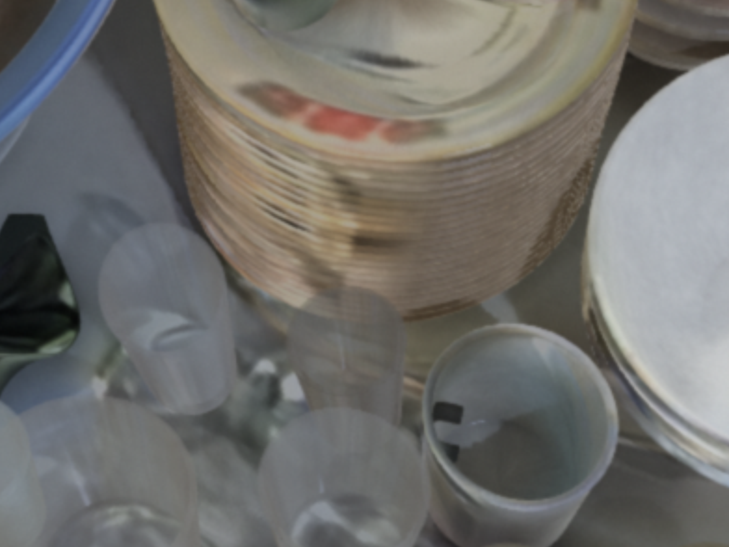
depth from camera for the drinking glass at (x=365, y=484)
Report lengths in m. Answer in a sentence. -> In camera coordinates, the drinking glass at (x=365, y=484) has a depth of 0.813 m.
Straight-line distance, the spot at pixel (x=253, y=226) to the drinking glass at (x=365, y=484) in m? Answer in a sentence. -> Measured point to point, the spot at pixel (x=253, y=226) and the drinking glass at (x=365, y=484) are 0.125 m apart.
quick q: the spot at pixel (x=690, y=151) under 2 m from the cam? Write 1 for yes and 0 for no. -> 1
